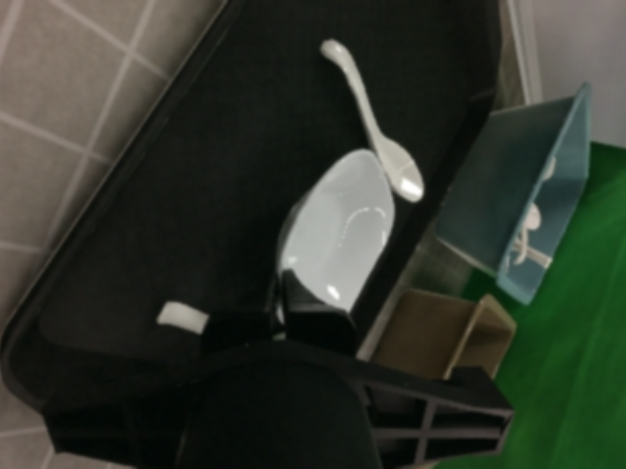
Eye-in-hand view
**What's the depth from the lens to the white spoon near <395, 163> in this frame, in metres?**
0.308

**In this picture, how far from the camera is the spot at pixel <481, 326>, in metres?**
0.592

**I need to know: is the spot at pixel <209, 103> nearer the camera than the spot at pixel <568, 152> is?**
yes

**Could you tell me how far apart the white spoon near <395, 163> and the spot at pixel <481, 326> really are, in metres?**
0.412

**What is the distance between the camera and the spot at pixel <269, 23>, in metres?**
0.180

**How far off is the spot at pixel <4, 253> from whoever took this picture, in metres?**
0.128

